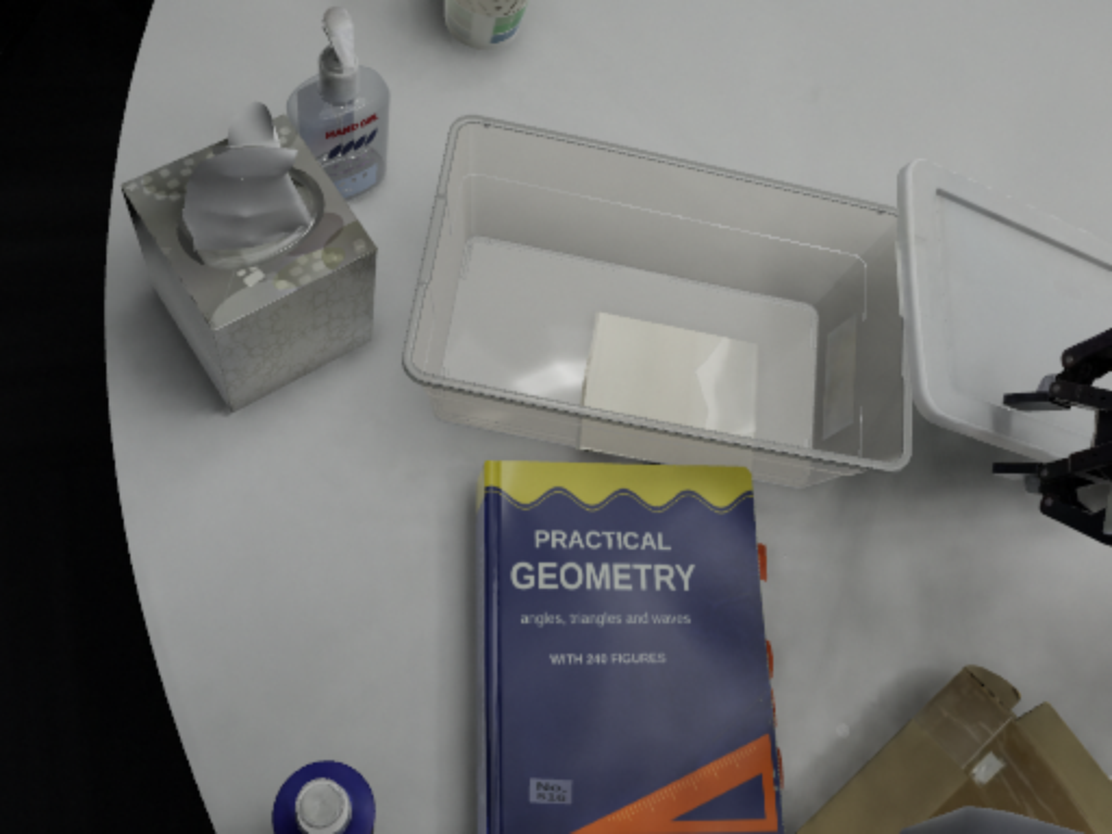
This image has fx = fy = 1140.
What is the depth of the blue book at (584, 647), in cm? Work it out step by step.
True size ≈ 19.0 cm
Edges: (476, 647), (771, 647)
Size in the image = 771 − 476 = 295 px
Depth = focal length × true size ÷ size in the image = 1140 × 19.0 ÷ 295 = 73.4 cm
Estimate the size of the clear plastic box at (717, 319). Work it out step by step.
True size ≈ 32.8 cm
Edges: (421, 260), (907, 357)
Size in the image = √((907 − 421)² + (357 − 260)²) = 496 px
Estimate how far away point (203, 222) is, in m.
0.671
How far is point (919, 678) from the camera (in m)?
0.793
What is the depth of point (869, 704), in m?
0.780
